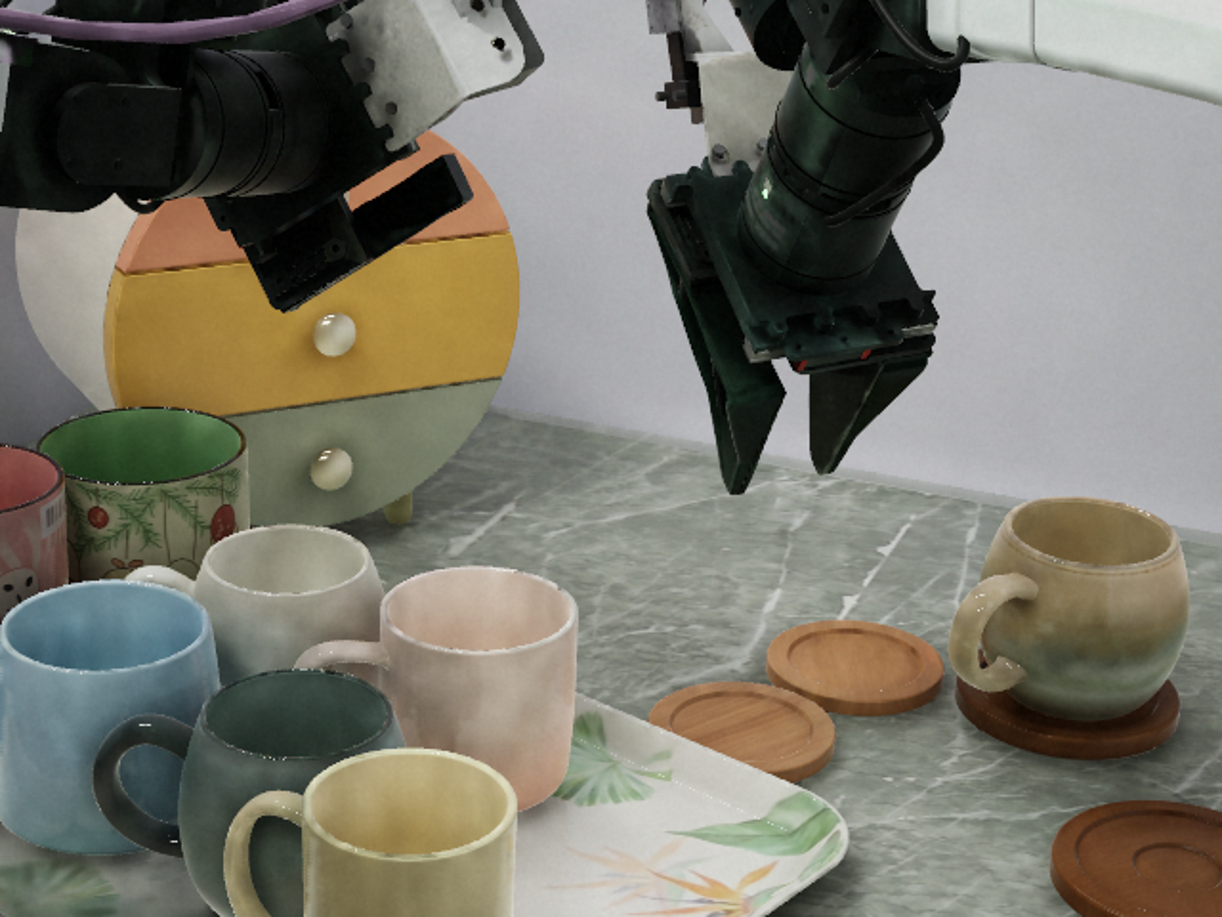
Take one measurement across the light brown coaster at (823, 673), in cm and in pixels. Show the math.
Actual size ≈ 9.0 cm
Edge pixels: (766, 660), (943, 675)
Size in the image = sqrt((943 - 766)^2 + (675 - 660)^2) = 178 px
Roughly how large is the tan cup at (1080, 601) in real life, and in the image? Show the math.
Actual size ≈ 11.7 cm
Edge pixels: (1037, 712), (1119, 502)
Size in the image = sqrt((1119 - 1037)^2 + (712 - 502)^2) = 225 px
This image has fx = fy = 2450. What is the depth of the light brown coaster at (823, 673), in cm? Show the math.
Depth = focal length * actual size / size in the image = 2450 * 9.0 / 178 = 123.9 cm
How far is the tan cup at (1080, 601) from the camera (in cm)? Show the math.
Depth = focal length * actual size / size in the image = 2450 * 11.7 / 225 = 127.4 cm
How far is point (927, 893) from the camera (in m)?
1.07
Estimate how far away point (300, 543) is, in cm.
117.3
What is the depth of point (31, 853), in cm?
105.6
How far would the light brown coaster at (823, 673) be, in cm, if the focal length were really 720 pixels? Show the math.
Depth = focal length * actual size / size in the image = 720 * 9.0 / 178 = 36.4 cm
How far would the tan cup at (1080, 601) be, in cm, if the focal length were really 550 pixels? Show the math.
Depth = focal length * actual size / size in the image = 550 * 11.7 / 225 = 28.6 cm
